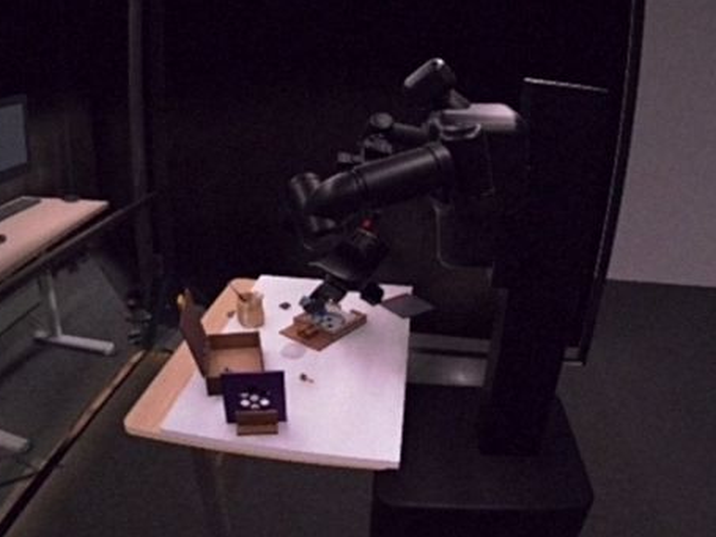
What is the depth value of the wooden-framed board near x=317, y=337?
a) 0.14 meters
b) 0.64 meters
c) 0.30 meters
d) 1.37 meters
d) 1.37 meters
Is it the case that the spot at pixel x=499, y=251 lies farther from the camera than the spot at pixel x=450, y=151?
a) Yes
b) No
a) Yes
Determine whether the craft box near x=219, y=353 is located at a distance greater than 0.6 meters from the camera.
a) No
b) Yes
b) Yes
Estimate how far the wooden-framed board near x=317, y=337 lies from the spot at pixel x=557, y=126 in the physical scene.
a) 1.53 meters
b) 0.79 meters
c) 2.97 meters
b) 0.79 meters
From this vantage point, how far off is the spot at pixel x=557, y=126?
a) 1.06 meters
b) 4.75 meters
c) 2.25 meters
a) 1.06 meters
Tell me the distance from the viewpoint to the spot at pixel x=219, y=460.
a) 1.25 meters
b) 0.74 meters
c) 0.26 meters
d) 0.43 meters
a) 1.25 meters
